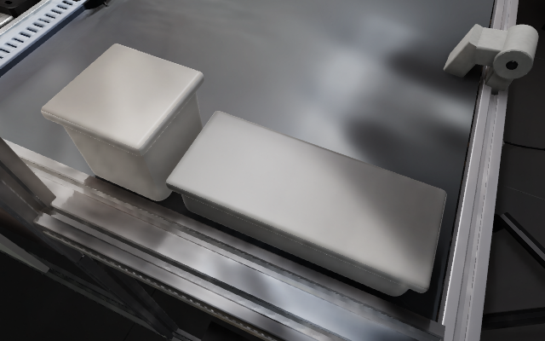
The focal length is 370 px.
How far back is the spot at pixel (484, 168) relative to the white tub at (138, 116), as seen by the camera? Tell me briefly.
0.112 m, approximately.
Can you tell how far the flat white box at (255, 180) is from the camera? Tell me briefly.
Roughly 0.294 m from the viewpoint.
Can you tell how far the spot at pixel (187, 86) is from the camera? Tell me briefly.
Close to 0.294 m.
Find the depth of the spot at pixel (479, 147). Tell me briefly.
Close to 0.390 m.
